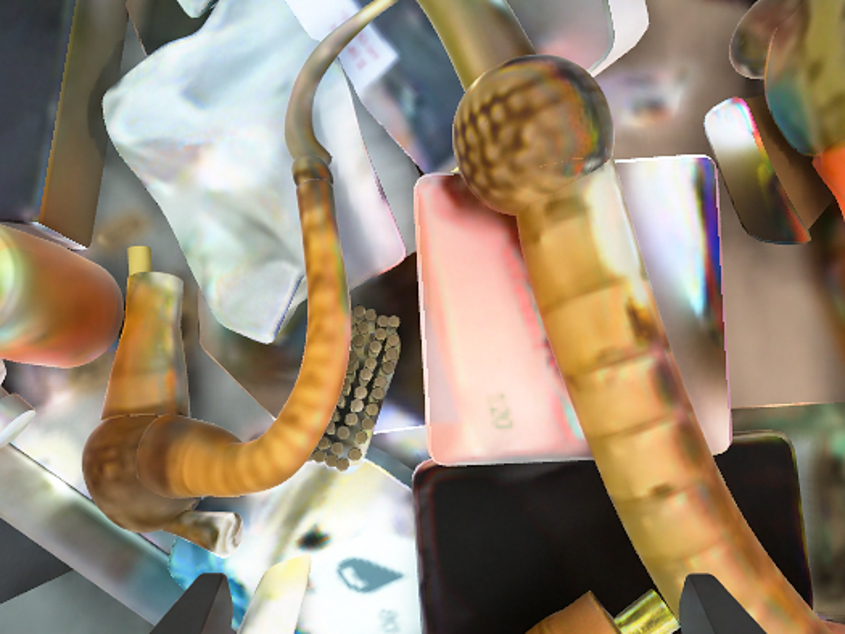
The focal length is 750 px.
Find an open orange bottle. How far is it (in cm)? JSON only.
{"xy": [63, 306], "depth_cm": 26.3}
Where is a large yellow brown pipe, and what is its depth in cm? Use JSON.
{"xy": [560, 152], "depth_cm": 23.8}
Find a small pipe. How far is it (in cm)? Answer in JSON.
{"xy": [156, 480], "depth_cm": 26.9}
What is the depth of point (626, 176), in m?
0.264
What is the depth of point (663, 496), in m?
0.237
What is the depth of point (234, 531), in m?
0.279
